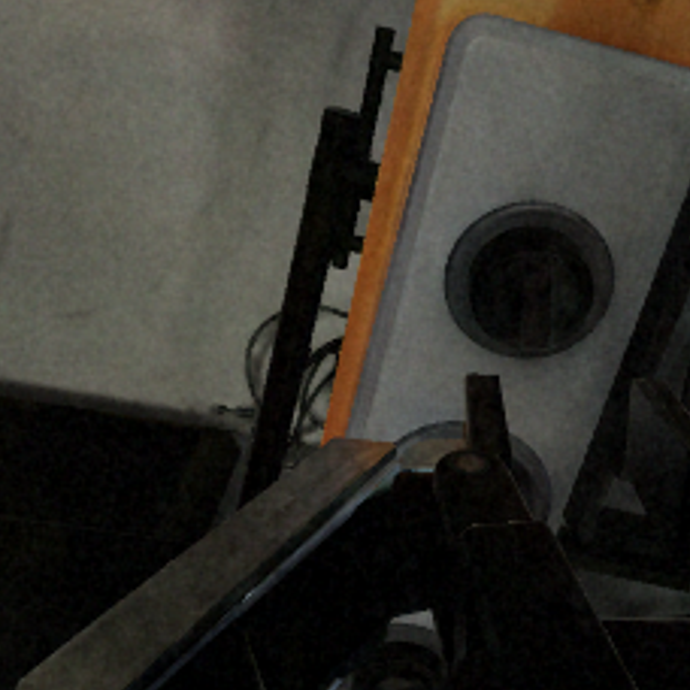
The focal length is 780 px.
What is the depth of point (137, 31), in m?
0.77
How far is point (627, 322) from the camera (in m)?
0.23
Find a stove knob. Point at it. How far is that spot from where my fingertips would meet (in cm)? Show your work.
Where the fingertips would meet: pixel (562, 415), depth ≈ 17.0 cm
Stove knob: pixel (537, 307), depth ≈ 20.8 cm
Ahead = object depth - fingertip depth = 20.8 - 17.0 = 3.8 cm
Right of the fingertips ≈ -0.1 cm
Down from the fingertips ≈ -2.0 cm
Straight-line distance = √(ahead² + right² + down²) = √(3.8² + (-0.1)² + (-2.0)²) = 4.3 cm
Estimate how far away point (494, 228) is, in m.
0.22
